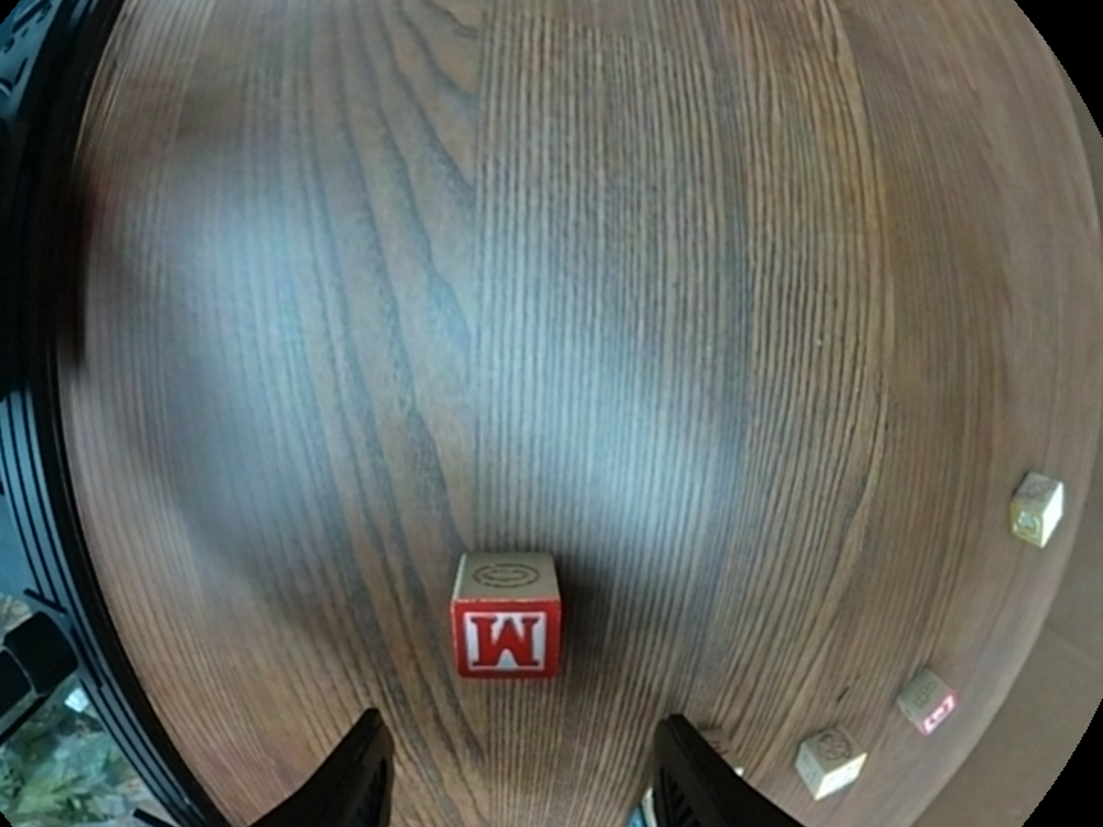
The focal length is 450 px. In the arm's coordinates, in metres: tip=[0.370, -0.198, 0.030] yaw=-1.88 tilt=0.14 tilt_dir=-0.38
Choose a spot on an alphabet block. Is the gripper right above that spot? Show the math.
Alphabet block: at (507, 617)
Going straight down, the gripper lands at: (522, 671)
Offset right in the image: about -0.004 m
Offset up in the image: about 0.021 m
Image right, in the arm's axes = (cos(yaw), sin(yaw)) = (cos(-1.88), sin(-1.88)) = (-0.304, -0.953)
Image up, in the arm's axes = (-sin(yaw), cos(yaw)) = (0.953, -0.304)
Move = offset right * image right + offset up * image up = -0.004 * (-0.304, -0.953) + 0.021 * (0.953, -0.304) = (0.021, -0.003) m
New position = tip + move = (0.370, -0.198) + (0.021, -0.003) = (0.391, -0.201) m
Distance to move = sqrt(0.021^2 + (-0.003)^2) = 0.021 m
Lined up (within 0.02 m)? 0.021 >= 0.02, so no
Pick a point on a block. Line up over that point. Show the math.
Block: at (1016, 507)
Going straight down, the gripper lands at: (522, 671)
Offset right in the image: about 0.299 m
Offset up in the image: about 0.017 m
Image right, in the arm's axes = (cos(yaw), sin(yaw)) = (cos(-1.88), sin(-1.88)) = (-0.304, -0.953)
Image up, in the arm's axes = (-sin(yaw), cos(yaw)) = (0.953, -0.304)
Move = offset right * image right + offset up * image up = 0.299 * (-0.304, -0.953) + 0.017 * (0.953, -0.304) = (-0.075, -0.290) m
New position = tip + move = (0.370, -0.198) + (-0.075, -0.290) = (0.295, -0.488) m
Distance to move = sqrt((-0.075)^2 + (-0.290)^2) = 0.300 m
Already lined up (within 0.02 m)? 0.300 >= 0.02, so no
